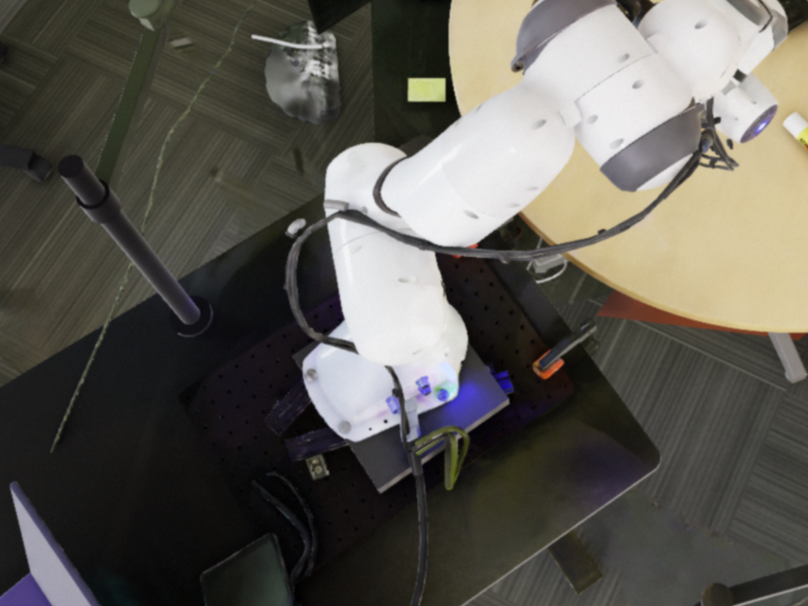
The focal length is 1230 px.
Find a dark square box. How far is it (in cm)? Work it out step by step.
Position in the image: (253, 589)
Edge pixels: (205, 600), (288, 579)
Apparent span = √((288 − 205)² + (600 − 579)²) = 86 px
Actual span ≈ 10.5 cm
Distance = focal length × actual span / apparent span = 1230 × 10.5 / 86 = 150.2 cm
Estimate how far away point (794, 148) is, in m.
1.930
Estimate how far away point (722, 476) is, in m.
2.414
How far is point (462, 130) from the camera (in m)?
1.185
